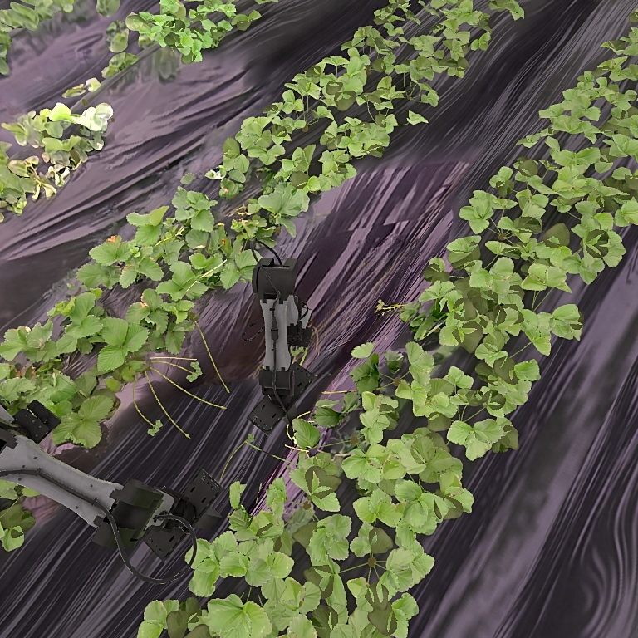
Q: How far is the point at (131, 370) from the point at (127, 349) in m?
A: It comes to 0.07 metres.
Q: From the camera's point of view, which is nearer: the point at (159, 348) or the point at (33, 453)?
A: Looks like the point at (33, 453).
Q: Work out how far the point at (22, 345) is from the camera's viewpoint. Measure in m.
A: Close to 1.22 metres.
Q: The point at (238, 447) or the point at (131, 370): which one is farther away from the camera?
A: The farther one is the point at (238, 447).
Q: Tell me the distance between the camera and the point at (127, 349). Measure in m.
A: Approximately 1.20 metres.
